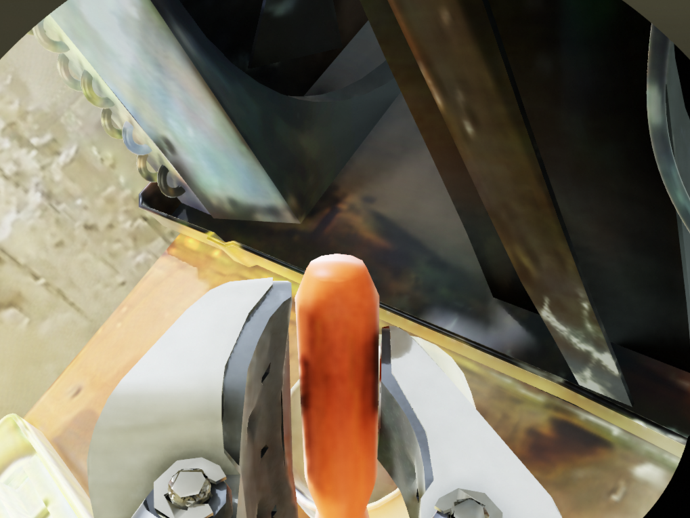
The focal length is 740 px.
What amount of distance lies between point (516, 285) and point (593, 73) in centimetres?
17.1

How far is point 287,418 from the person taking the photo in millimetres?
133

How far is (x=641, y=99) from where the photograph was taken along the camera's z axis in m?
0.23

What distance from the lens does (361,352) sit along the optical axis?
129 mm

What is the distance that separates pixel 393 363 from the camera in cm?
12.3

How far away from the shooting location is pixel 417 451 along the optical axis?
0.369ft

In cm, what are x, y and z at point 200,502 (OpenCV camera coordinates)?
(-1.7, 2.9, 8.7)

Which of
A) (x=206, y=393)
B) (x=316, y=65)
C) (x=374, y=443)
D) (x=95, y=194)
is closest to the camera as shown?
(x=206, y=393)

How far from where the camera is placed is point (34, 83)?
4.068ft

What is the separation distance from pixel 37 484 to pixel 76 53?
270 mm

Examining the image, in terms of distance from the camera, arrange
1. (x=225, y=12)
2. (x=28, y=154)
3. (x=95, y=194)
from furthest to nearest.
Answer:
1. (x=95, y=194)
2. (x=28, y=154)
3. (x=225, y=12)

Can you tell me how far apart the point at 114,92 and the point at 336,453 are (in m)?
0.39

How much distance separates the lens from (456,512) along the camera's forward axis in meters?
0.09

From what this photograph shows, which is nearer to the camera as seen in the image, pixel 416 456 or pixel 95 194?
pixel 416 456

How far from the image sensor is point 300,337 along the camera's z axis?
131mm

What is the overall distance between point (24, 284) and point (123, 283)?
202 mm

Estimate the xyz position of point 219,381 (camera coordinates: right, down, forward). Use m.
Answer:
(-0.016, 0.016, 0.095)

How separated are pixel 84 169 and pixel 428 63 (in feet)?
4.06

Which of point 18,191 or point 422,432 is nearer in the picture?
point 422,432

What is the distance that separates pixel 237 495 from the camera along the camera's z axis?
0.09 metres

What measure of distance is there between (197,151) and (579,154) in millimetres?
289

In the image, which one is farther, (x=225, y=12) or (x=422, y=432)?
(x=225, y=12)

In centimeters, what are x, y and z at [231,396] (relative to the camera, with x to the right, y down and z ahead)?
(-1.5, 1.8, 9.5)
